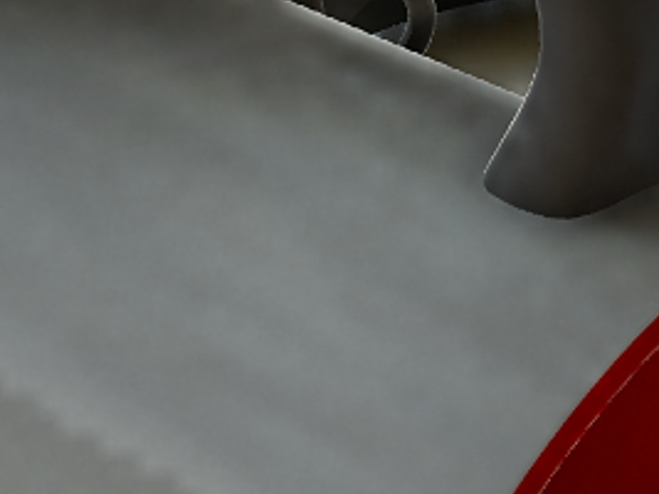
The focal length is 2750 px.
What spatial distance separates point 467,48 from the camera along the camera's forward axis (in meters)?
0.478

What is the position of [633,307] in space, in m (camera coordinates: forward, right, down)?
(0.226, 0.025, 0.005)

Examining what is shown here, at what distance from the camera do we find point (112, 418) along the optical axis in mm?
236

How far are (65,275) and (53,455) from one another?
0.016 m

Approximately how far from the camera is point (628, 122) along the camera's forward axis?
0.773ft

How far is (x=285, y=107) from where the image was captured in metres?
0.249

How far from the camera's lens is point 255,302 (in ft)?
0.768

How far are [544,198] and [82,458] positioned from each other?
0.045 m

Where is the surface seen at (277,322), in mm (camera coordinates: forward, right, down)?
(232, -4, 6)

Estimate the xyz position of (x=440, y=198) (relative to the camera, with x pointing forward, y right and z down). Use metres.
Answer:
(0.238, 0.010, -0.004)

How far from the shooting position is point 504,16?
1.583 ft

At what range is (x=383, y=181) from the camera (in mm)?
240

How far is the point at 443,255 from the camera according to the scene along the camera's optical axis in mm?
233

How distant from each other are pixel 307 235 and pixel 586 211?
0.079 ft

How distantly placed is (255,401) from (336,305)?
1.1cm

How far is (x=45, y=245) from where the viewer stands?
244mm
